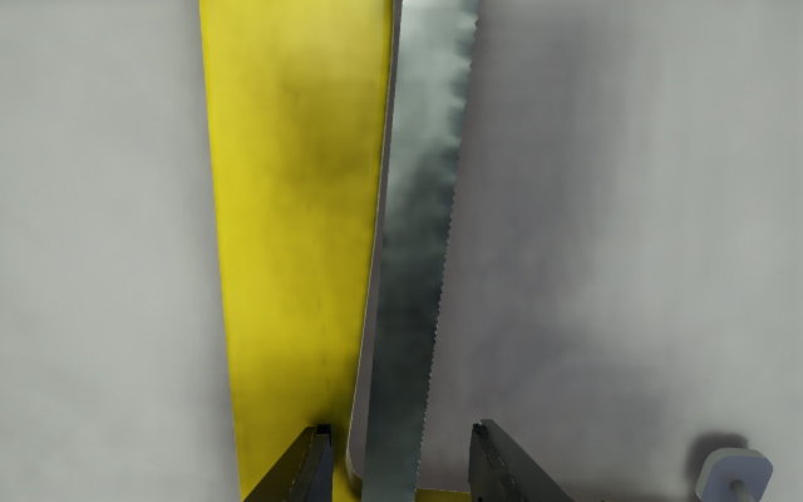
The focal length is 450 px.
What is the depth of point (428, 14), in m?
0.068
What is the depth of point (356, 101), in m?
0.071
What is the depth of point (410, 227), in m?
0.078
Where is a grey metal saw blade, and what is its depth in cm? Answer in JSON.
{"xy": [398, 325], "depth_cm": 8.4}
